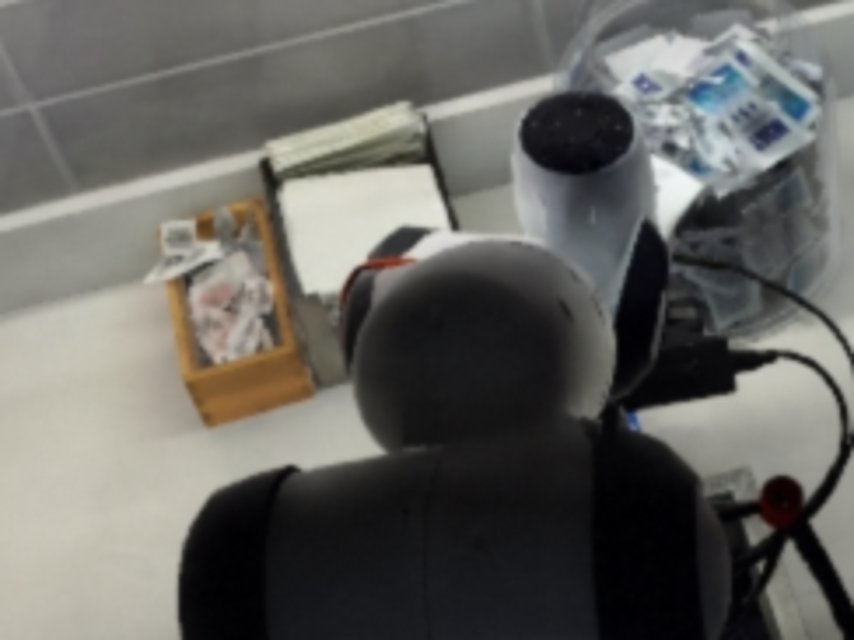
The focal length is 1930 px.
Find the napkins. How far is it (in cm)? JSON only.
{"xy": [330, 148], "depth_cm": 155.0}
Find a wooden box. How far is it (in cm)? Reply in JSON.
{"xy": [218, 393], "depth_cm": 150.1}
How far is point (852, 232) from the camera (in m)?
1.600
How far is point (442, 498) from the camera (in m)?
0.739
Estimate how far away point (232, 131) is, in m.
1.574
